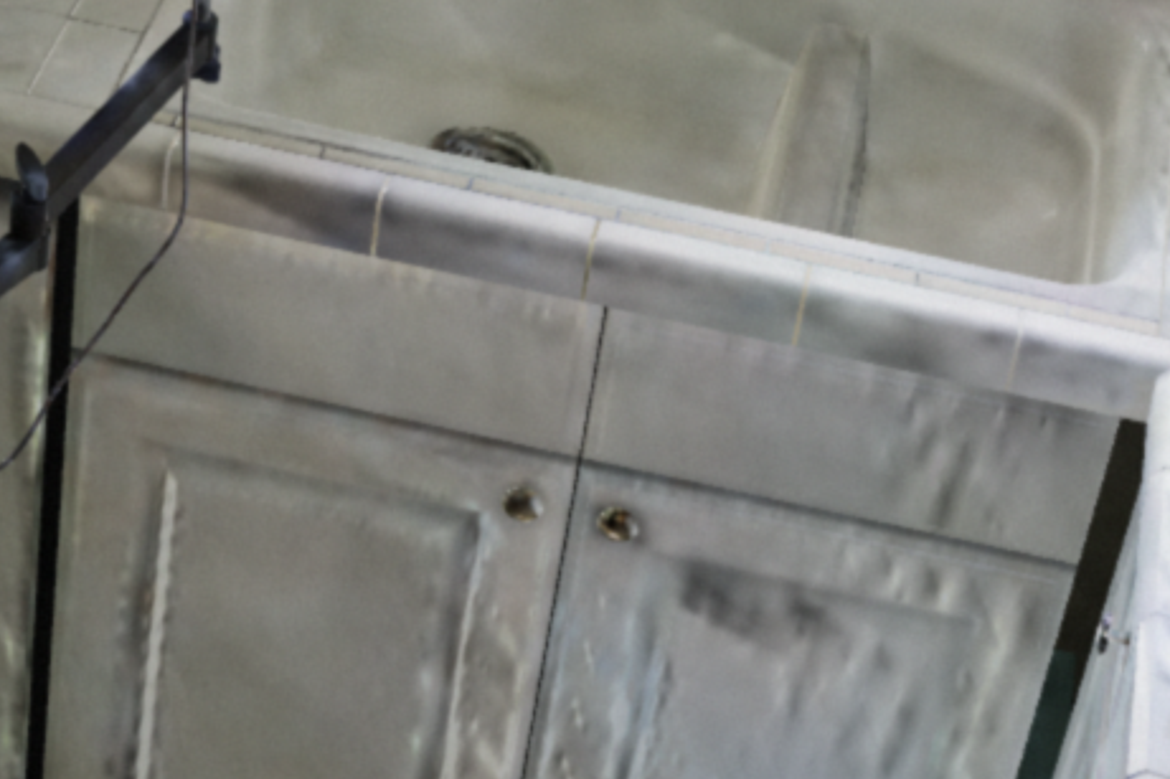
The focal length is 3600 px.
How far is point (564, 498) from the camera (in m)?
2.76
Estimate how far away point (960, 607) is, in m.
2.75
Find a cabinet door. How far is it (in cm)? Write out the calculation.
Position in the image: (331, 630)
Opposite edges: (53, 623), (532, 708)
Size in pixels = √((532 - 53)² + (708 - 623)²) = 486 px
Physical size ≈ 39.7 cm
Depth = focal length × physical size / size in pixels = 3600 × 39.7 / 486 = 294.1 cm
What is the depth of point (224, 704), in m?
2.95
